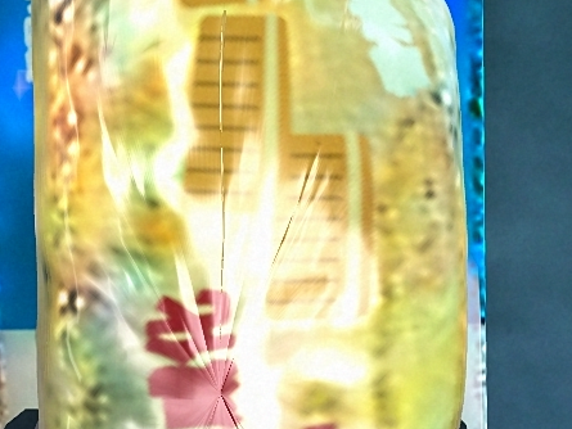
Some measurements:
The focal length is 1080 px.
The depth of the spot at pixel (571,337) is 0.261 metres.
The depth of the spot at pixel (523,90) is 0.255 metres.
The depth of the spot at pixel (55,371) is 0.139 metres.
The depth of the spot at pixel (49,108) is 0.138 metres.
